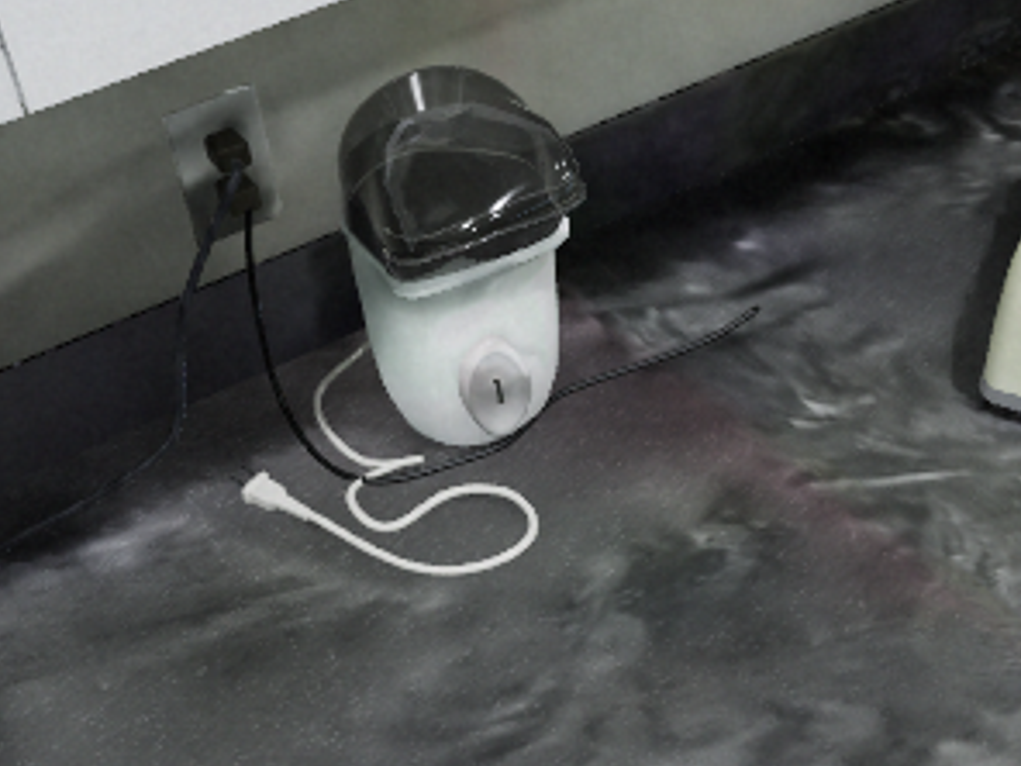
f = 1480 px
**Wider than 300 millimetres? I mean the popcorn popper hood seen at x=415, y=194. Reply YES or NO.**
NO

